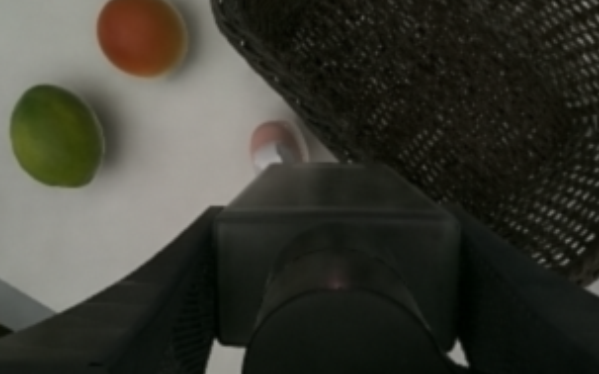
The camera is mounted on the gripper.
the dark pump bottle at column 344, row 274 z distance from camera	6.6 cm
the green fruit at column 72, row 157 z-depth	29.7 cm
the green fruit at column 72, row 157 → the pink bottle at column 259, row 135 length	15.2 cm
